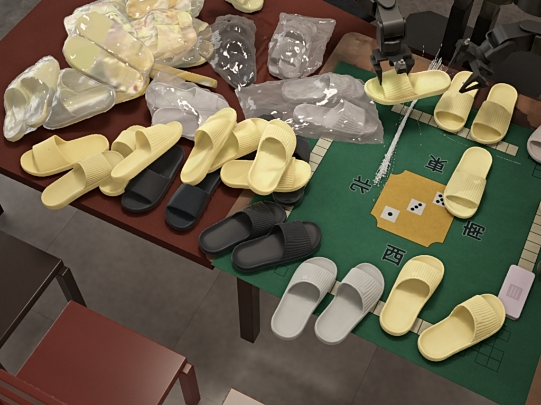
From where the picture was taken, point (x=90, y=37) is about 7 ft away.
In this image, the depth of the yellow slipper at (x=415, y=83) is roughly 7 ft.
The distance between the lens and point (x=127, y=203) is 7 ft.
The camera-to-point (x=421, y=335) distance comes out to 6 ft.
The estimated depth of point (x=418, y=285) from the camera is 6 ft.
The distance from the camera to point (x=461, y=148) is 7 ft.
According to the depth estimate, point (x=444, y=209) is 7 ft from the camera.
